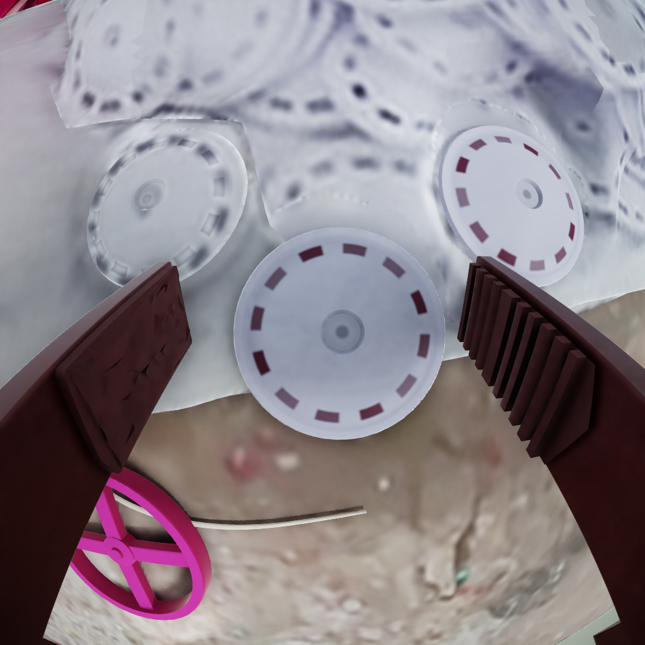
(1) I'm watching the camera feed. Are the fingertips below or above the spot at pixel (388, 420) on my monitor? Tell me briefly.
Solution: In the 2D image, the fingertips are above the spot at pixel (388, 420).
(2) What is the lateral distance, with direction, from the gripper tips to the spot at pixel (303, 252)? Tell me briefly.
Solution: Should be 0.5cm to the left.
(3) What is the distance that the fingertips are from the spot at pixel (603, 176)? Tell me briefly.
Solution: I'd put it at 10.6cm.
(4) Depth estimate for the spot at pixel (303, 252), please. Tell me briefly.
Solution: Around 8.0cm.
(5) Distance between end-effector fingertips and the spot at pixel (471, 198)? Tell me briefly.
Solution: Looks like 4.9cm.
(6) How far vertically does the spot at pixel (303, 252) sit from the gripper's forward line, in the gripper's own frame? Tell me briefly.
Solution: You need 0.9cm up.
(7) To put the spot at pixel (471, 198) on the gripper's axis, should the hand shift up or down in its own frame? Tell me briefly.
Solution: Go up.
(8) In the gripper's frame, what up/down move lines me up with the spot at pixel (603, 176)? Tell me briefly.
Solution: Go 4.0cm up.
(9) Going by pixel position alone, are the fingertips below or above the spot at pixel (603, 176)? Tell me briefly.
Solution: The fingertips appear below the spot at pixel (603, 176) in the frame.
